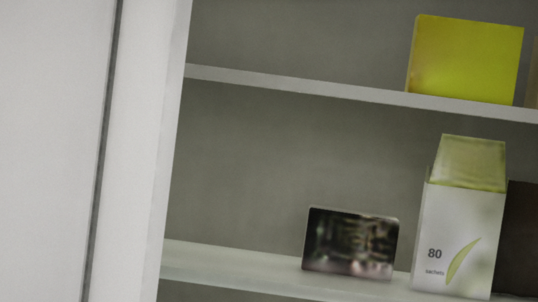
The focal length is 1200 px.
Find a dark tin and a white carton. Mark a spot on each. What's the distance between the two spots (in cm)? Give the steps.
Dark tin: at (352, 242), depth ≈ 183.4 cm
White carton: at (458, 233), depth ≈ 177.8 cm
Difference in the image plane ≈ 15.3 cm
Depth difference = 183.4 - 177.8 = 5.6 cm
Distance = √(difference in the image plane² + depth difference²) = √(15.3² + 5.6²) = 16.3 cm
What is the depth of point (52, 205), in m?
1.69
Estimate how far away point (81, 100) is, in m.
1.67
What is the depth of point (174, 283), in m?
2.01
